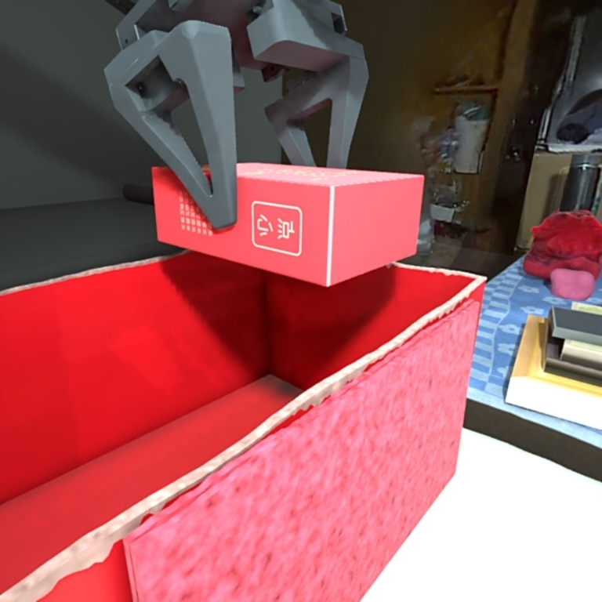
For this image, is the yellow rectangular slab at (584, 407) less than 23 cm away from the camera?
Nope.
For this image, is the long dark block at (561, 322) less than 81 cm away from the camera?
Yep.
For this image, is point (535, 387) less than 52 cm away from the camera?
Yep.
